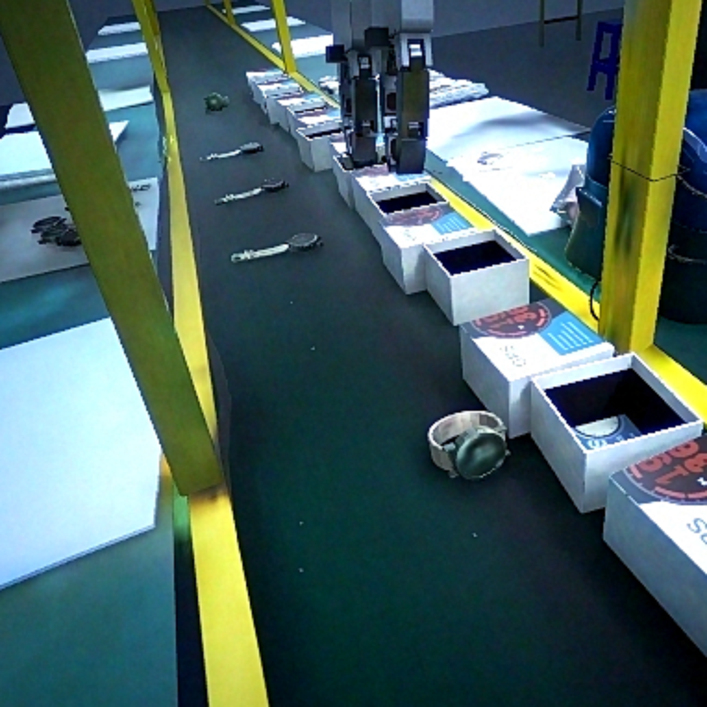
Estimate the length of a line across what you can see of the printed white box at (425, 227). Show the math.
True span ≈ 12.1 cm
Edges: (388, 269), (448, 203)
Span in pixels = √((448 - 388)² + (269 - 203)²) = 89 px
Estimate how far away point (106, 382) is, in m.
0.655
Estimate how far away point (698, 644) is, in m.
0.373
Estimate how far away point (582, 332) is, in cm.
55.3
